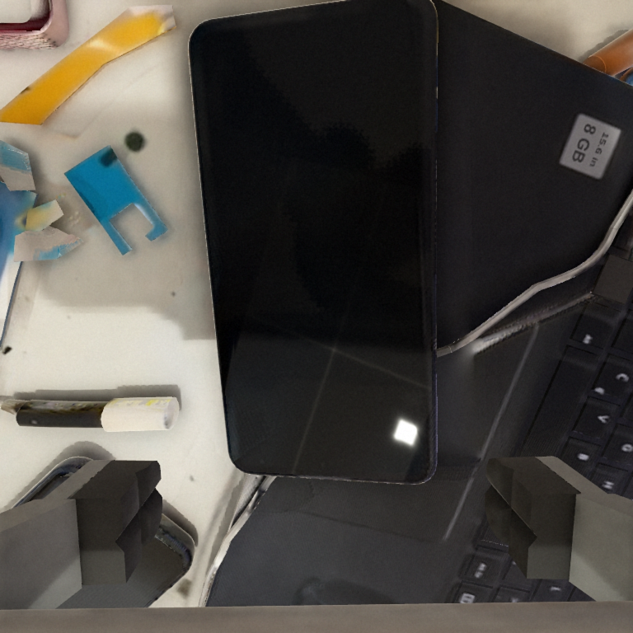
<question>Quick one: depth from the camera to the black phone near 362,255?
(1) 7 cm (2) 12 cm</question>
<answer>2</answer>
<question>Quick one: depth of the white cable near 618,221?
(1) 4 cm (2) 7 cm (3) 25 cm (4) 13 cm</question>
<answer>4</answer>
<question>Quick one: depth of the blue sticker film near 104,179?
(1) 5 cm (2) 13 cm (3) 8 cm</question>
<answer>2</answer>
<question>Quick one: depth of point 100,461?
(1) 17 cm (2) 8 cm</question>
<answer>2</answer>
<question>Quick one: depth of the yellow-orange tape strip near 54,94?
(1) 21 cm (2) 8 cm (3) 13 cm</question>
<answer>3</answer>
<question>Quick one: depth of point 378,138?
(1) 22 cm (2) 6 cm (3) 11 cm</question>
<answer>3</answer>
